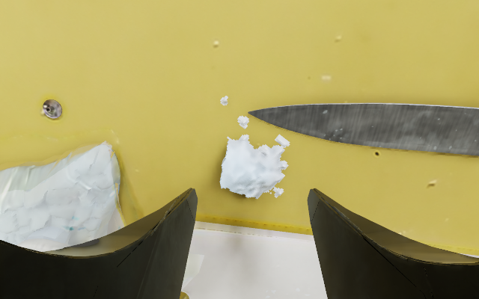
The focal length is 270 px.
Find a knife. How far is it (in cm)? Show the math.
Pixel: (437, 123)
Edge pixels: (362, 145), (365, 103)
Size in pixels = √((365 − 362)² + (145 − 103)²) = 42 px
Physical size ≈ 2.8 cm
Depth = focal length × physical size ÷ size in pixels = 270 × 2.8 ÷ 42 = 18.0 cm
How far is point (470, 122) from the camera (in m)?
0.166
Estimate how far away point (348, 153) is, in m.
0.180
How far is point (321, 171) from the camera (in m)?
0.184
